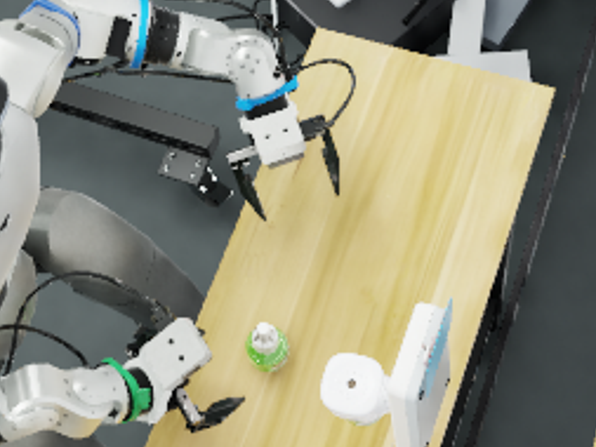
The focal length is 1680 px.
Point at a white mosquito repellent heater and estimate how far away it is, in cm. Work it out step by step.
Pixel: (349, 403)
Endpoints: (355, 355), (355, 420)
Span in pixels = 420 - 355 = 65 px
Real span ≈ 5.9 cm
Depth = focal length · real span / span in pixels = 1680 · 5.9 / 65 = 152.5 cm
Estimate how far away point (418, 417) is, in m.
1.46
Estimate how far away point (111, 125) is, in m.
2.62
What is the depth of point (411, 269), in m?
1.86
